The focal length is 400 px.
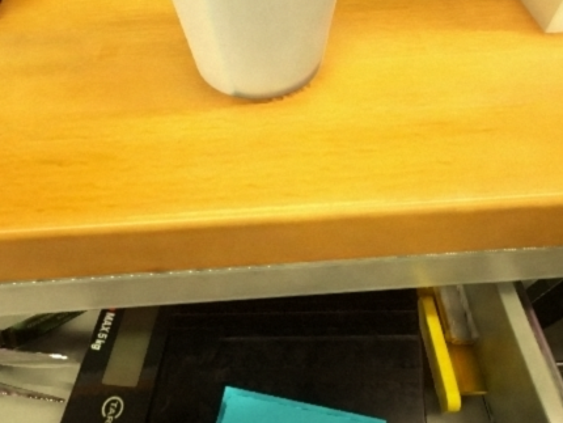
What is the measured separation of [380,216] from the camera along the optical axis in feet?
0.459

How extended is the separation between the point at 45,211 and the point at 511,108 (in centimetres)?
18.2

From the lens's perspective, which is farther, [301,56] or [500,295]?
[500,295]

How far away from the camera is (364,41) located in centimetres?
19.0

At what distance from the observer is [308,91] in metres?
0.171

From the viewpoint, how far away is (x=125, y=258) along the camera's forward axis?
0.154 metres

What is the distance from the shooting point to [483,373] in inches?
9.43

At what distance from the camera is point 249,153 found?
152mm

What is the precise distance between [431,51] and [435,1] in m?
0.043

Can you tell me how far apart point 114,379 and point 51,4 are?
0.208 meters

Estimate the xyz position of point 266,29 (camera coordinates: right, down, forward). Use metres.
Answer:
(-0.005, -0.062, 0.136)

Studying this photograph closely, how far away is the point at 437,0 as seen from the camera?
20.7 cm

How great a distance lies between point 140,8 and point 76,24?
0.107 ft

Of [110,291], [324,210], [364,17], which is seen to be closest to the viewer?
[324,210]

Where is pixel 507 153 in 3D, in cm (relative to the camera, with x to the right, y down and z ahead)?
(8.4, -2.2, 14.9)

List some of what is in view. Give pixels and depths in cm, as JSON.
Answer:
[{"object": "silver metal tools", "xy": [7, 355], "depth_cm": 23.0}]

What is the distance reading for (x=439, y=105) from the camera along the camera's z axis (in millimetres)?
164

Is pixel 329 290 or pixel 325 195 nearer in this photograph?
pixel 325 195
